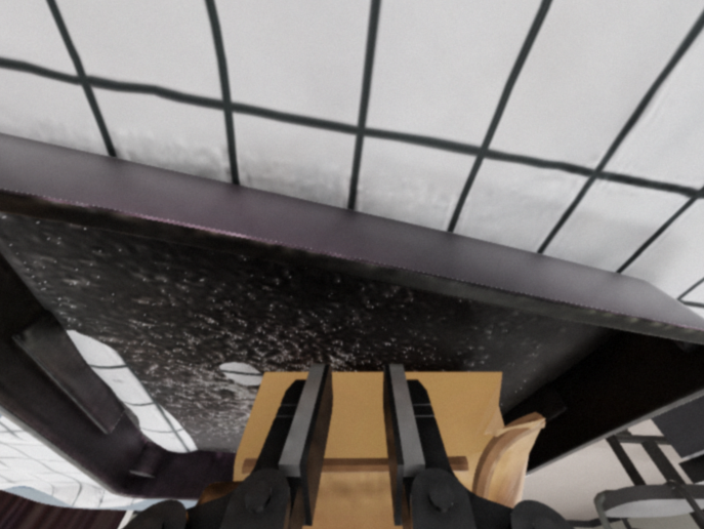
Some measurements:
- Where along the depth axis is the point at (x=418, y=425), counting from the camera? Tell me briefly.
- The point at (x=418, y=425) appears at a camera distance of 7.5 cm.
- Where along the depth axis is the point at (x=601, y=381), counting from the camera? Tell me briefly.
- The point at (x=601, y=381) appears at a camera distance of 12.4 cm.
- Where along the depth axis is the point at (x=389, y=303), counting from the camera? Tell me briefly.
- The point at (x=389, y=303) appears at a camera distance of 11.6 cm.
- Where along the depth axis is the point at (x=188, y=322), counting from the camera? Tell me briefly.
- The point at (x=188, y=322) appears at a camera distance of 13.2 cm.
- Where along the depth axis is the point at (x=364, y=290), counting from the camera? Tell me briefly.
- The point at (x=364, y=290) appears at a camera distance of 11.1 cm.
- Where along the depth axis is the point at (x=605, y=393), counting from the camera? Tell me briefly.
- The point at (x=605, y=393) appears at a camera distance of 12.2 cm.
